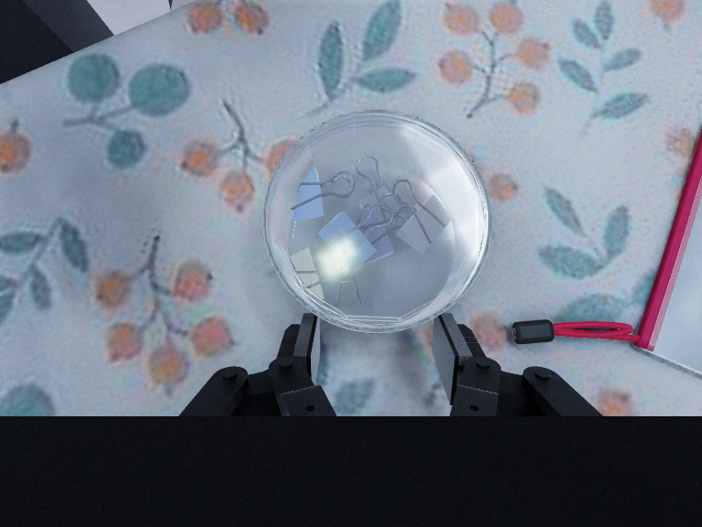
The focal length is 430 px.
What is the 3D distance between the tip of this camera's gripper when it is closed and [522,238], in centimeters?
10.1

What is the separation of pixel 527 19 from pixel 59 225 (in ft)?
0.955

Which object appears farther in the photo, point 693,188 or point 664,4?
point 664,4

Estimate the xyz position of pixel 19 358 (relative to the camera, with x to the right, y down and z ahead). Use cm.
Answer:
(-17.1, 4.9, 22.0)

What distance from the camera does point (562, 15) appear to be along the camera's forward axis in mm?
253

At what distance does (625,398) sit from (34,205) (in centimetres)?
32.9

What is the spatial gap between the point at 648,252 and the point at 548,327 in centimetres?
7.3

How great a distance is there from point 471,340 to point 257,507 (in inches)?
6.31

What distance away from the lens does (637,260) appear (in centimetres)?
22.9

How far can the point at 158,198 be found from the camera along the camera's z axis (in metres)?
0.234

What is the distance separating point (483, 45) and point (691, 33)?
123 mm

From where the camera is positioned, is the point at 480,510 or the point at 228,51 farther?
the point at 228,51

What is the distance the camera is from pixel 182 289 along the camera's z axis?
226mm

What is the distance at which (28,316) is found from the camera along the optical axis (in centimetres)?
22.4

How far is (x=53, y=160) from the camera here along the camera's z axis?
23.8 cm

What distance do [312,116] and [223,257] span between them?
0.094 metres

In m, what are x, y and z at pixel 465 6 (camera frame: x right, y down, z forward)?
(0.068, -0.153, 0.254)

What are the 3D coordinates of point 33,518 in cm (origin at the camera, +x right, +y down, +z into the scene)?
(-1.7, 1.4, 2.3)

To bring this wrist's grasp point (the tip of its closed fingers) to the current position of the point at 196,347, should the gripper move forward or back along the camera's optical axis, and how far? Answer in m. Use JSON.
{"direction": "forward", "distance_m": 0.030}

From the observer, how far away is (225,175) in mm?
236

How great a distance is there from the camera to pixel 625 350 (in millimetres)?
221

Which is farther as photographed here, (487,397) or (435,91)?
(435,91)

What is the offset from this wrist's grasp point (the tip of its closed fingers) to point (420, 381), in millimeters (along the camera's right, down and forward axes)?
(24, 28, 27)

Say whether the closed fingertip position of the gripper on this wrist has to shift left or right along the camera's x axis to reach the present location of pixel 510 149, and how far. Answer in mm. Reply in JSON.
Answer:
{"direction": "right", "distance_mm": 78}

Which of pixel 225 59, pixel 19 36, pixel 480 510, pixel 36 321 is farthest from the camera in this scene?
pixel 19 36

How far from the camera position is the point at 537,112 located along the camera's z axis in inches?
9.55

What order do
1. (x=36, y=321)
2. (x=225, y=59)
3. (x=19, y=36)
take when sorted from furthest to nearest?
(x=19, y=36)
(x=225, y=59)
(x=36, y=321)
